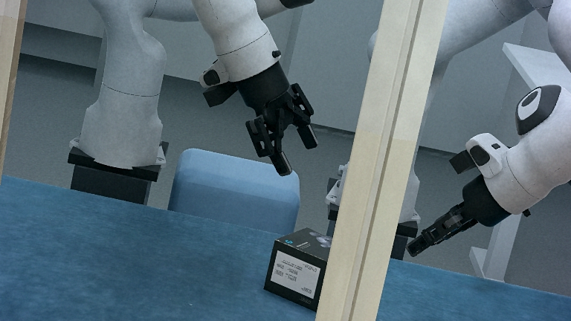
measured distance the surface at (227, 0) to the surface at (54, 283): 49 centimeters.
measured distance the surface at (418, 310) to the surface at (146, 87): 68 centimeters.
measured distance the surface at (260, 70) to the surface at (19, 319): 51 centimeters.
viewer distance to the surface at (260, 70): 216 centimeters.
farthest of the surface at (146, 87) and the surface at (227, 0): The surface at (146, 87).
the surface at (19, 319) depth from viewpoint: 201 centimeters.
